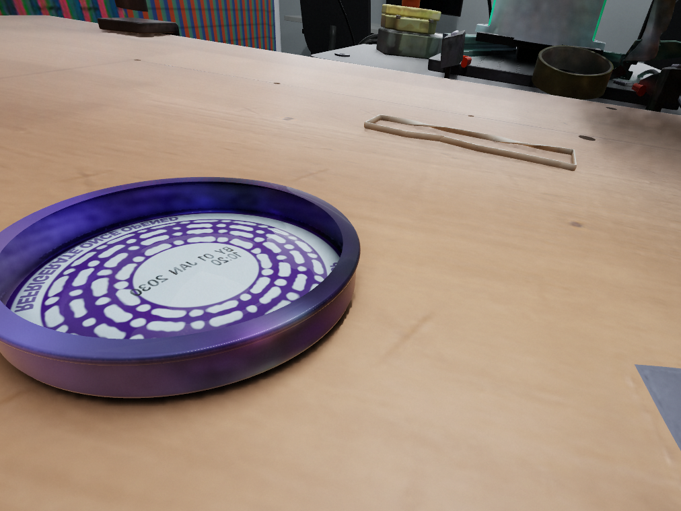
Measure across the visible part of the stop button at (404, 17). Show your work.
True span ≈ 8.3 cm
Endpoints: (381, 15), (436, 21)
Span in pixels = √((436 - 381)² + (21 - 15)²) = 55 px
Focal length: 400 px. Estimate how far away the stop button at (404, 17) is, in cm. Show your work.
Distance from the camera = focal length × true span / span in pixels = 400 × 8.3 / 55 = 60.4 cm
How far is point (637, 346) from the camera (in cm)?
8.5
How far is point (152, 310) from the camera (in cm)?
7.4
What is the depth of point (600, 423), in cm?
6.7
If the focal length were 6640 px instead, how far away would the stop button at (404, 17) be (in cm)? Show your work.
Distance from the camera = focal length × true span / span in pixels = 6640 × 8.3 / 55 = 1002.0 cm
